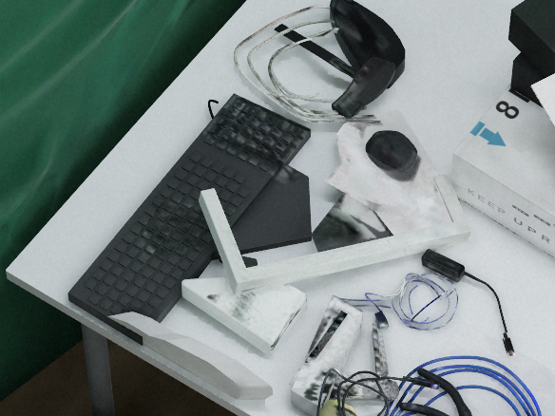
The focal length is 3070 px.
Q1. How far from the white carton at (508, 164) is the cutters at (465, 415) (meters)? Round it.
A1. 0.4 m

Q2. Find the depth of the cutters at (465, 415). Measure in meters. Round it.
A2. 4.4 m

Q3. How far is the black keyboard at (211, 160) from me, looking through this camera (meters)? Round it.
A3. 4.6 m

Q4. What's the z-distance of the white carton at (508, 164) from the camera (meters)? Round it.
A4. 4.5 m

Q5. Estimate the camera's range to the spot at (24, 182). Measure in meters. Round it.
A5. 4.5 m

